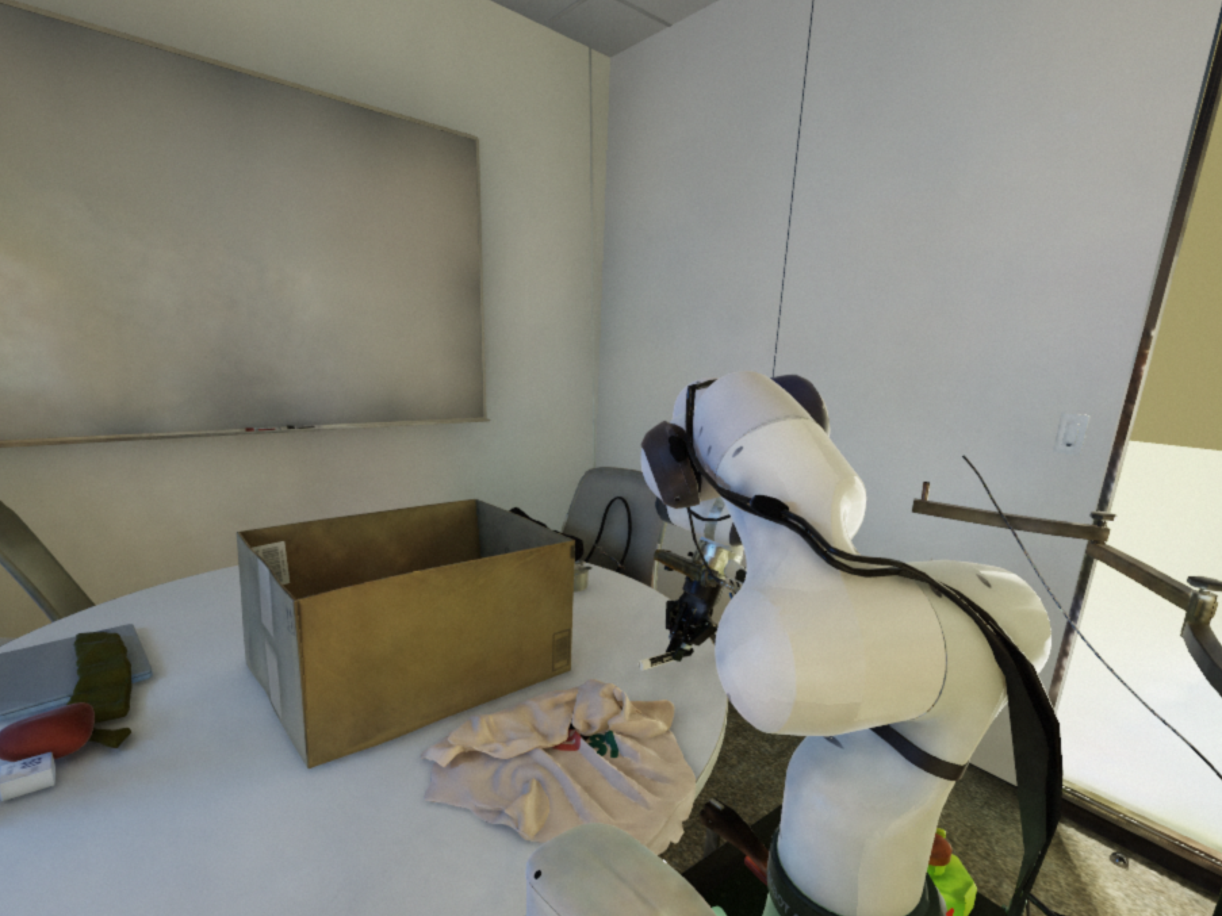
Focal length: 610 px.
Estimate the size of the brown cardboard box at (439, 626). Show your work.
True size: about 56.7 cm
Opposite edges: (245, 653), (572, 609)
Size in pixels = sqrt((572 - 245)^2 + (653 - 609)^2) = 330 px
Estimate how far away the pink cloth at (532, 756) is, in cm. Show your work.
True size: about 38.8 cm
Opposite edges: (429, 746), (694, 774)
Size in pixels = sqrt((694 - 429)^2 + (774 - 746)^2) = 266 px
Distance = focal length * true size / size in pixels = 610 * 38.8 / 266 = 89.0 cm
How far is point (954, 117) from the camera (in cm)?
188.5
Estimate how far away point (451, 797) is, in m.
0.813
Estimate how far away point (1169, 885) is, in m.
1.640
